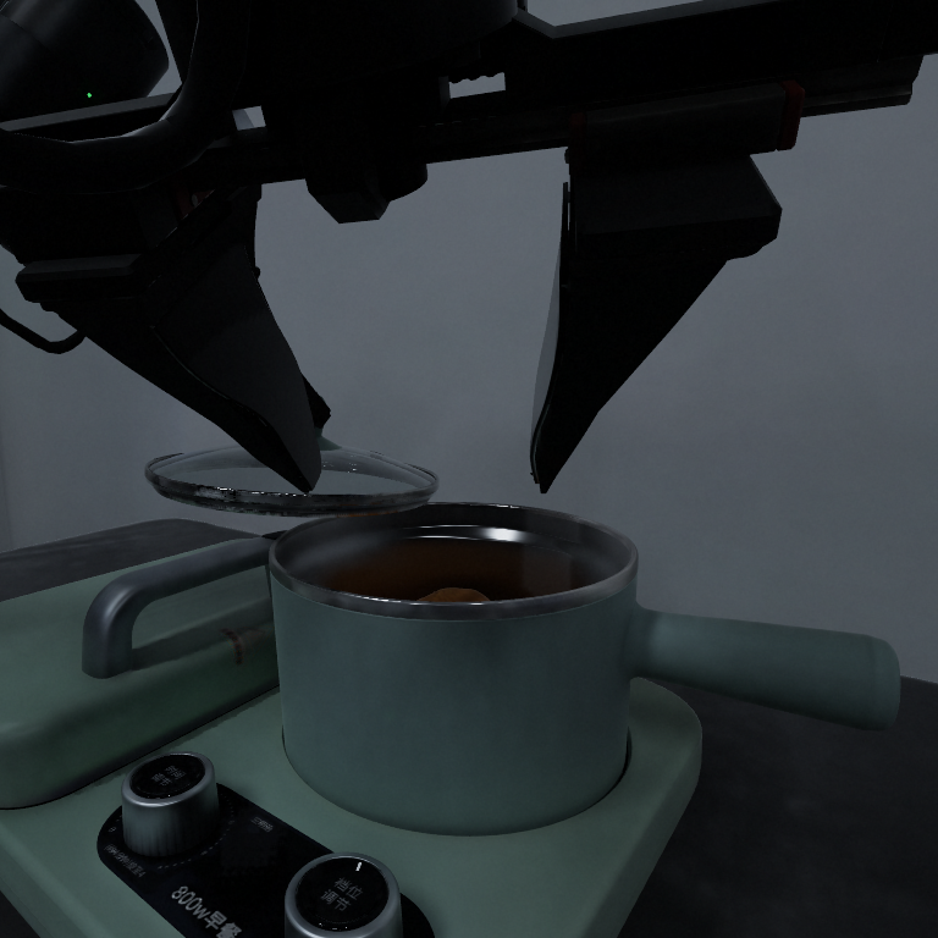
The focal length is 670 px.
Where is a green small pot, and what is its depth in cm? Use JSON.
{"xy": [538, 694], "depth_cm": 22.8}
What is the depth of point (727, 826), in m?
0.315
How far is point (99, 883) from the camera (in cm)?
21.7
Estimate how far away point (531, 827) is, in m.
0.237
